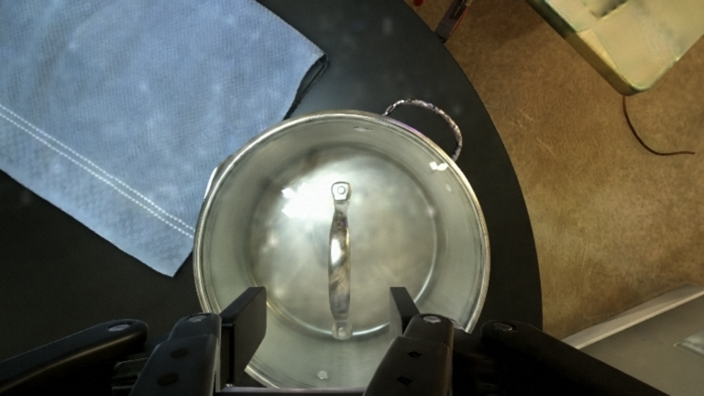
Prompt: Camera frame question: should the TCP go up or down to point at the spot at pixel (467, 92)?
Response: Up

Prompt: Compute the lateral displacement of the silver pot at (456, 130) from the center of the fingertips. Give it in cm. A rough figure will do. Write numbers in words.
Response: Right: eleven centimetres

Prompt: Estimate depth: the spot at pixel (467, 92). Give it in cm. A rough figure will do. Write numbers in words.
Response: Thirty-seven centimetres

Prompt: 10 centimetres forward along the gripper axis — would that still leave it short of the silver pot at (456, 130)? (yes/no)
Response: Yes

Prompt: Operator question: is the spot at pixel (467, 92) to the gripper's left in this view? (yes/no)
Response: No

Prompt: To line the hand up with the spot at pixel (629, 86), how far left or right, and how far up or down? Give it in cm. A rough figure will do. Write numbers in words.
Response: Right: thirty-four centimetres, up: eighteen centimetres

